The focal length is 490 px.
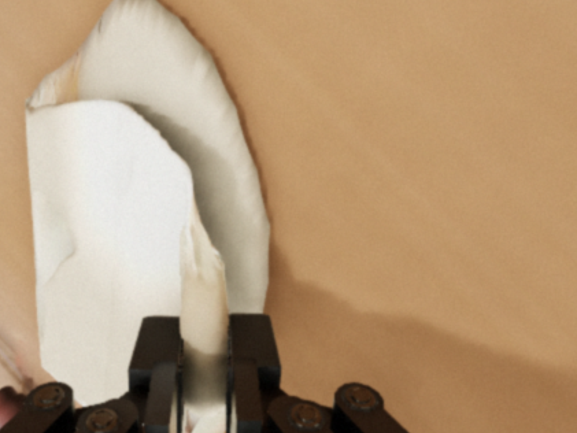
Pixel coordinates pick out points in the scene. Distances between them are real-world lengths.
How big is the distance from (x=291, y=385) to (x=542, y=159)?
8.1 centimetres

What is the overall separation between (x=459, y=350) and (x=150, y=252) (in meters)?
0.07

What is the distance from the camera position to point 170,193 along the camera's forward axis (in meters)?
0.10

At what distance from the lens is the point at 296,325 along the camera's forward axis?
12.4 cm

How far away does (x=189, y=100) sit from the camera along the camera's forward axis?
4.19 inches

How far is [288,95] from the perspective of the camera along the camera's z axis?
4.05 inches

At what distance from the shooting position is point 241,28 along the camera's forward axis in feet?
0.33

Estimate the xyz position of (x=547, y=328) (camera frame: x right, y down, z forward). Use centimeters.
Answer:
(4.8, 2.1, 10.1)

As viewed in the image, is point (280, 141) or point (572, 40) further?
point (280, 141)

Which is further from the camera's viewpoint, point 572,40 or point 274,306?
point 274,306

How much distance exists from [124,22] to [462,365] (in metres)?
0.10

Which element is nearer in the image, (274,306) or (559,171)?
(559,171)

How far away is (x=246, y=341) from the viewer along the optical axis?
0.09m

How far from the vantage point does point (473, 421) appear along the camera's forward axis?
115 millimetres

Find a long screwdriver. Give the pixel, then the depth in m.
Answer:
(0, 399), 0.175 m

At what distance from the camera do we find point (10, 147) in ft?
0.47

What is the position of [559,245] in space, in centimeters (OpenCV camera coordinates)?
(4.7, 0.5, 9.5)

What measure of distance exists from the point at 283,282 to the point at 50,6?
91 millimetres
